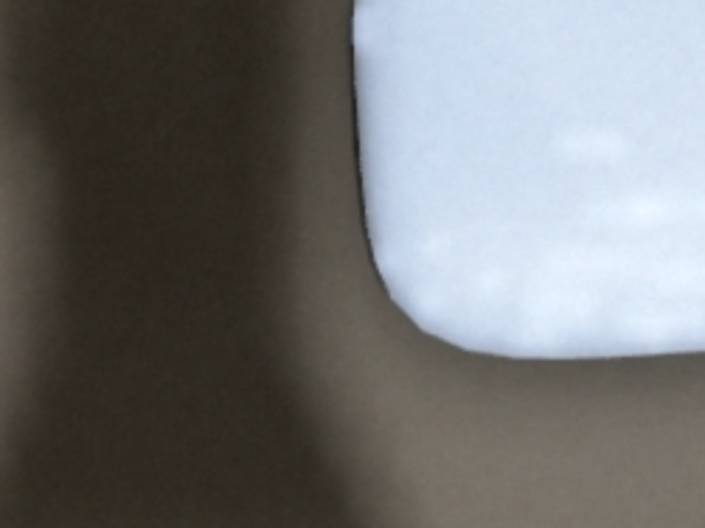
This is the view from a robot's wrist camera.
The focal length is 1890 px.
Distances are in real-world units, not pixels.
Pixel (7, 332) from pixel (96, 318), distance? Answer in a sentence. My estimate is 0.008 metres.
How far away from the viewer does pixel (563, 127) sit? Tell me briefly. Depth: 0.170 metres.
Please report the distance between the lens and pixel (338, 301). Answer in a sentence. I'd estimate 0.183 metres.
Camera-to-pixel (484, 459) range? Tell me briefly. 0.179 metres, roughly.
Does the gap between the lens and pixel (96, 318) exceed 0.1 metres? yes
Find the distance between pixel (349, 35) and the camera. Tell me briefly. About 0.190 metres.
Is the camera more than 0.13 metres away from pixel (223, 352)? yes
